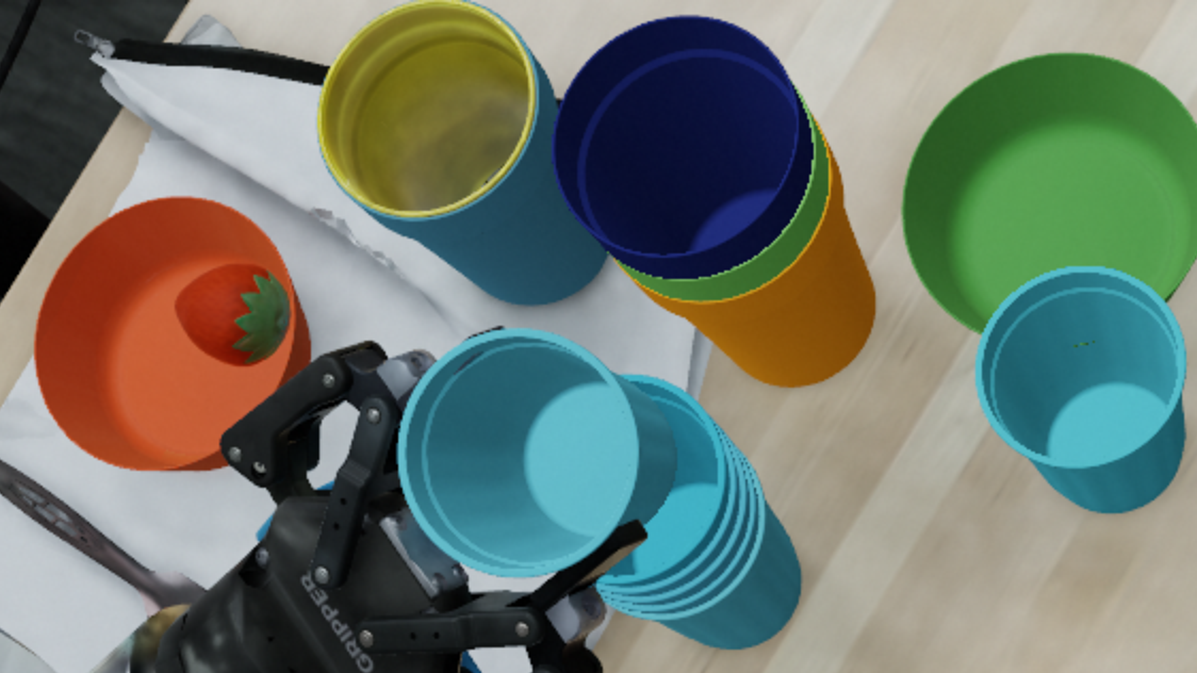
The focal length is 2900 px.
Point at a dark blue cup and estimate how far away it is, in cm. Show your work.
Location: (729, 167)
Edges: (623, 32), (739, 264)
Size in the image = sqrt((739 - 623)^2 + (264 - 32)^2) = 259 px
True size ≈ 9.3 cm
Depth = focal length * true size / size in the image = 2900 * 9.3 / 259 = 104.1 cm
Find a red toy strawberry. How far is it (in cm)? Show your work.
Location: (235, 301)
Edges: (200, 276), (275, 351)
Size in the image = sqrt((275 - 200)^2 + (351 - 276)^2) = 106 px
True size ≈ 4.4 cm
Depth = focal length * true size / size in the image = 2900 * 4.4 / 106 = 120.4 cm
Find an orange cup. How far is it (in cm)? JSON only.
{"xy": [838, 294], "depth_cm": 110.9}
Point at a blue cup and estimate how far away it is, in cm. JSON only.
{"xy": [527, 228], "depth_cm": 112.4}
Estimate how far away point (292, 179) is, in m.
1.24
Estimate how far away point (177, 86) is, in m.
1.27
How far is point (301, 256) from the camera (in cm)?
125.7
